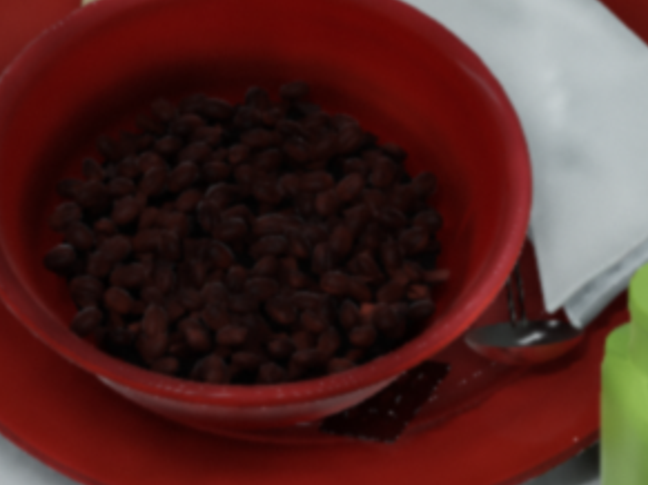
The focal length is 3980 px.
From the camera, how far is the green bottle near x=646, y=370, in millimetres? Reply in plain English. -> Maybe 1055 mm.
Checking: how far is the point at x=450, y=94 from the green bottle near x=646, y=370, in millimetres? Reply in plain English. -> 153 mm or so.
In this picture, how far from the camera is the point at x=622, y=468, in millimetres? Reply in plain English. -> Close to 1091 mm.
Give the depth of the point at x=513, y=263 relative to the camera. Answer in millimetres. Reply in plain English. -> The camera is 1127 mm from the point at x=513, y=263.
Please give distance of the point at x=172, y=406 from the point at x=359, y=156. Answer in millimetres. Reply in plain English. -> About 112 mm.
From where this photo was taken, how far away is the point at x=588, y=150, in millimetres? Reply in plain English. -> Its depth is about 1178 mm.
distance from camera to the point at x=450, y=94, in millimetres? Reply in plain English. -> It's about 1178 mm away.
